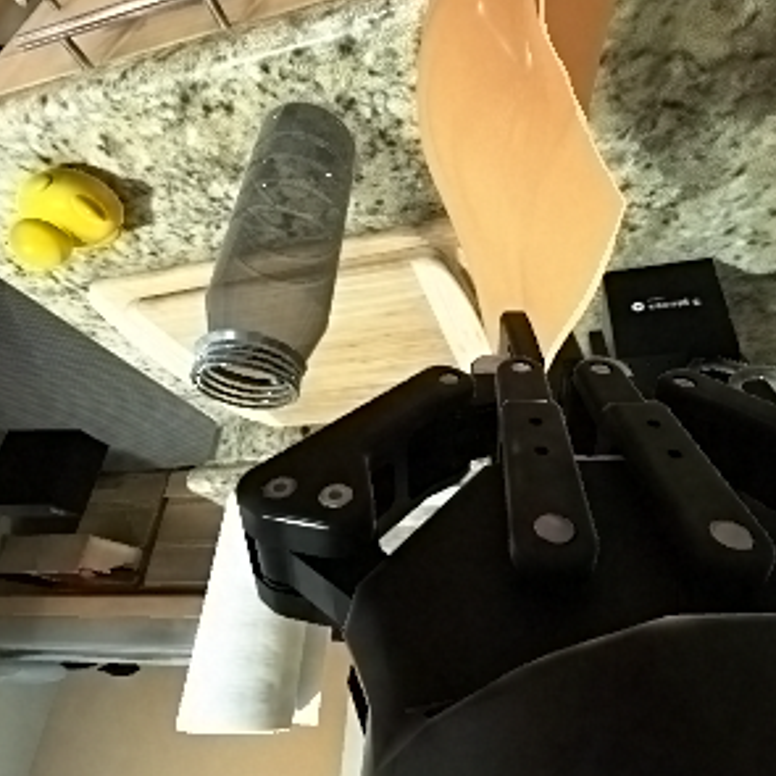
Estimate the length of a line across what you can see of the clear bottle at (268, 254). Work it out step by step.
True size ≈ 6.3 cm
Edge pixels: (221, 244), (336, 268)
Size in the image = sqrt((336 - 221)^2 + (268 - 244)^2) = 117 px
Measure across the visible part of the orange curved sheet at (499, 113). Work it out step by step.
True size ≈ 6.1 cm
Edge pixels: (418, 117), (589, 109)
Size in the image = sqrt((589 - 418)^2 + (117 - 109)^2) = 171 px
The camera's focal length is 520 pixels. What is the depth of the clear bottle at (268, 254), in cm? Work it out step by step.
Depth = focal length * true size / size in the image = 520 * 6.3 / 117 = 28.0 cm
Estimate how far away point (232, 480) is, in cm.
72.9
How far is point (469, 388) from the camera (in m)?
0.12
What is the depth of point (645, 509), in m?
0.09
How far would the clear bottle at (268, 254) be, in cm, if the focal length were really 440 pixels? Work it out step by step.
Depth = focal length * true size / size in the image = 440 * 6.3 / 117 = 23.7 cm
